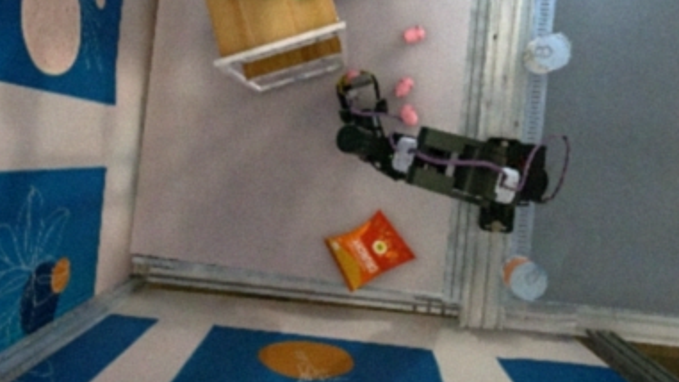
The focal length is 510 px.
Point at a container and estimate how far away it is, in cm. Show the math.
Location: (517, 275)
Opposite edges: (511, 289), (536, 265)
Size in pixels = sqrt((536 - 511)^2 + (289 - 265)^2) = 35 px
True size ≈ 7.0 cm
Distance = focal length * true size / size in pixels = 510 * 7.0 / 35 = 102.0 cm
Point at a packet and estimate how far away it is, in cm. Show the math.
Location: (357, 259)
Opposite edges: (337, 265), (399, 234)
Size in pixels = sqrt((399 - 337)^2 + (265 - 234)^2) = 69 px
True size ≈ 15.3 cm
Distance = focal length * true size / size in pixels = 510 * 15.3 / 69 = 113.1 cm
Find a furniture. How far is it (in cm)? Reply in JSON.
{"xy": [261, 52], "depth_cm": 78.1}
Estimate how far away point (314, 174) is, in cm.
113.9
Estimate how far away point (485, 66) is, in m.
1.11
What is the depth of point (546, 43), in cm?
102.5
